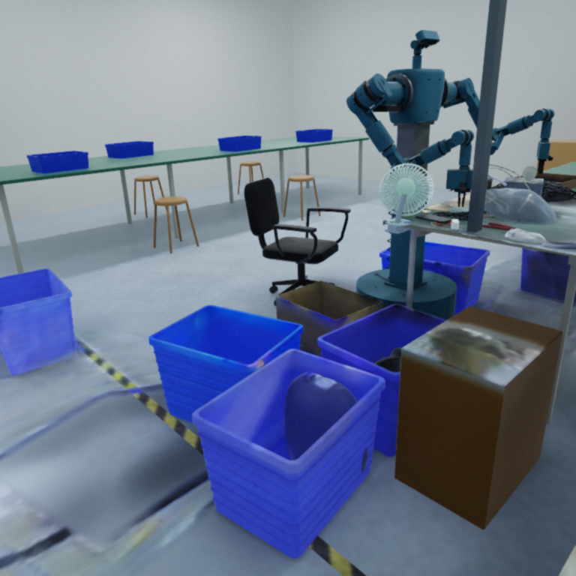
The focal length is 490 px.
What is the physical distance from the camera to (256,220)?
126.70 inches

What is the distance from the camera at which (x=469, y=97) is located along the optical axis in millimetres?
2641

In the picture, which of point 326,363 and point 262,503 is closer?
point 262,503

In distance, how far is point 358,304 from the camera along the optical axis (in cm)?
249.2

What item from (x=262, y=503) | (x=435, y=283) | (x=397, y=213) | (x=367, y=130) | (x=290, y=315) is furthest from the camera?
(x=435, y=283)

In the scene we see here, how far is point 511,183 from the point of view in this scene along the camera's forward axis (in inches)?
87.29

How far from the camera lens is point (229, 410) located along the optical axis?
1648mm

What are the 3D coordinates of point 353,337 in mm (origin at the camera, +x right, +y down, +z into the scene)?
(283, 215, 2111)

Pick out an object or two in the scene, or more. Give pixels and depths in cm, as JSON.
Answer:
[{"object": "desk fan", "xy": [400, 183], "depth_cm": 199.5}, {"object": "office chair", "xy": [266, 215], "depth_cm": 333.4}, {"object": "white crumpled rag", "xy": [523, 237], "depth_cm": 175.4}, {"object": "blue crate", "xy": [255, 427], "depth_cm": 177.6}]

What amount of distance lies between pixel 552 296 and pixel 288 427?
2329mm

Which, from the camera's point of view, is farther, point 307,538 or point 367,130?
point 367,130

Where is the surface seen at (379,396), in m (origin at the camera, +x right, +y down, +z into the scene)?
(0.311, 0.370, 1.671)

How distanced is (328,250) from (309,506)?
1.979 m

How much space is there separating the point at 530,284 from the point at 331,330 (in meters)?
1.852

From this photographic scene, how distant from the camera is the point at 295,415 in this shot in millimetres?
1749

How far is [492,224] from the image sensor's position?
78.46 inches

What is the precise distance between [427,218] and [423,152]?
1.159 feet

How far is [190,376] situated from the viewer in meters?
1.992
